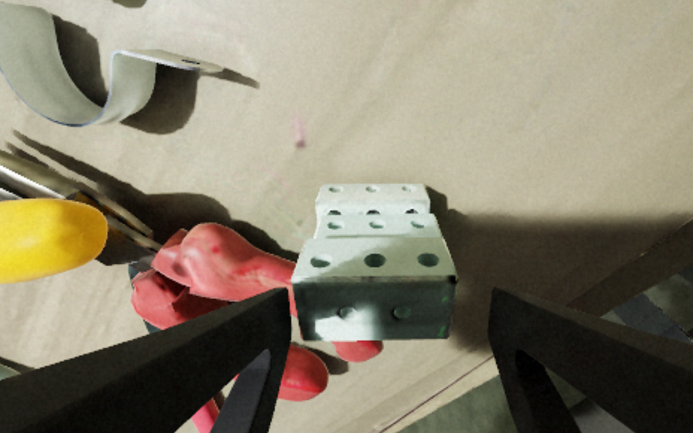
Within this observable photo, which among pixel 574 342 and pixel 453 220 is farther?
pixel 453 220

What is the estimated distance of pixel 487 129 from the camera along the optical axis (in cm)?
9.5

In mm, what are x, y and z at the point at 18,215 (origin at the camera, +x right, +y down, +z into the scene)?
(-79, -1, 83)

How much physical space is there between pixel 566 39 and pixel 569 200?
5.6 cm

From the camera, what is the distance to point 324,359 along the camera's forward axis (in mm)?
160

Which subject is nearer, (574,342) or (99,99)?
(574,342)

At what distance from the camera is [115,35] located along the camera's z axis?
9.4 cm

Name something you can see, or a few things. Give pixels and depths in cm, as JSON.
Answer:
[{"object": "metal clamp", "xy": [18, 48], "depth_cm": 8.8}, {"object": "white block", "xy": [344, 284], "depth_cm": 6.8}]

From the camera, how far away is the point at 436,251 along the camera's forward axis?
7.3cm

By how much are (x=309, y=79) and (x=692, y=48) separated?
0.382 ft

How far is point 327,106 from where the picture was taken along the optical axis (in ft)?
0.319

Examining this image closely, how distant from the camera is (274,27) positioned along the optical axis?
8.8 cm

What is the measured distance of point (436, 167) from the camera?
104 mm

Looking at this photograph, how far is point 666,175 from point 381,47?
112 mm

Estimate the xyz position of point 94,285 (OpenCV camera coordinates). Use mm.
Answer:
(-106, 29, 145)

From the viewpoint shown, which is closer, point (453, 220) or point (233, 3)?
point (233, 3)

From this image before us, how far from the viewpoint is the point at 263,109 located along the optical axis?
0.100 metres

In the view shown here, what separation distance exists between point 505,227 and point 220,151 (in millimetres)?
110
